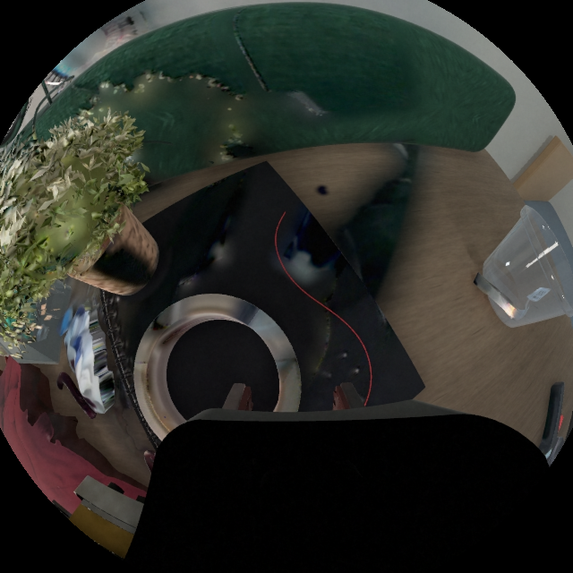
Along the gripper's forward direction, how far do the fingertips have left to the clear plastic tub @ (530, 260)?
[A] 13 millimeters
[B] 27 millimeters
A
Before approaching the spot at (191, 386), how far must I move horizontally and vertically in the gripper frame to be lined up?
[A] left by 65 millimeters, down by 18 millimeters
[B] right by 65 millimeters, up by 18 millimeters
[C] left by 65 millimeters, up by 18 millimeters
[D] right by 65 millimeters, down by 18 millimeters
A
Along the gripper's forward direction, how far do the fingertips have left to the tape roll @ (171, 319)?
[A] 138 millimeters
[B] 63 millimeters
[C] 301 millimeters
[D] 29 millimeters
D
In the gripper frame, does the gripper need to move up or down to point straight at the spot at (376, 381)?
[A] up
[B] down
B
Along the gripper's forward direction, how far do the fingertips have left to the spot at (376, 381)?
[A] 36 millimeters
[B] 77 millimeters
A
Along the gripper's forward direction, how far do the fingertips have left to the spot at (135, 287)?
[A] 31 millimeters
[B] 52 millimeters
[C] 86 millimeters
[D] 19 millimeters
B
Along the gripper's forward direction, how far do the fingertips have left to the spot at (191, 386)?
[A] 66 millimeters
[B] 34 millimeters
B
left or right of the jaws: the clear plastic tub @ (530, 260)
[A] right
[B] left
A
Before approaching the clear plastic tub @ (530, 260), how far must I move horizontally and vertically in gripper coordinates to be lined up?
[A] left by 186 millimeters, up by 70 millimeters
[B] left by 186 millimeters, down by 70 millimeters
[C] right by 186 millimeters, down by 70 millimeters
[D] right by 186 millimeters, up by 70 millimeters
D
